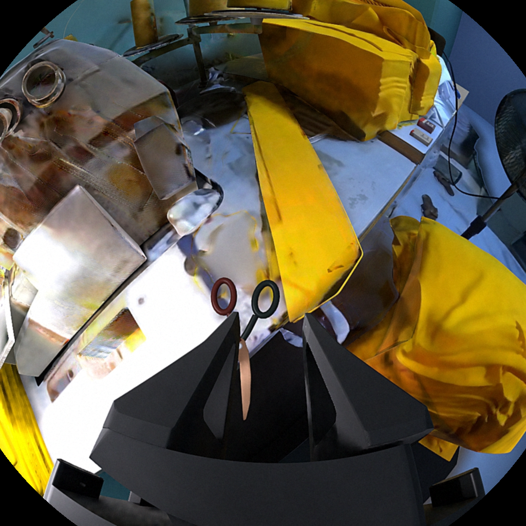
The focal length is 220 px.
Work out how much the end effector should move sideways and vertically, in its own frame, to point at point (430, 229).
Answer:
Right by 292mm, then down by 24mm.
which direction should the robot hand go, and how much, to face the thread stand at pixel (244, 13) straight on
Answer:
Left by 27mm, then up by 231mm.
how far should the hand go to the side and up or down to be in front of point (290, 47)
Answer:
Right by 25mm, then up by 249mm.
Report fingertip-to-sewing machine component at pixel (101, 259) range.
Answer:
About 138mm.
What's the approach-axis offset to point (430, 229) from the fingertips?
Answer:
About 240mm.
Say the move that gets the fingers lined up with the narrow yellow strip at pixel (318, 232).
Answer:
Right by 39mm, then up by 13mm.
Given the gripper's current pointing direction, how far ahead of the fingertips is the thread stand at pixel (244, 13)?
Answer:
About 133mm.
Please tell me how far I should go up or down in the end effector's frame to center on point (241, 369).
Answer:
Down by 56mm.
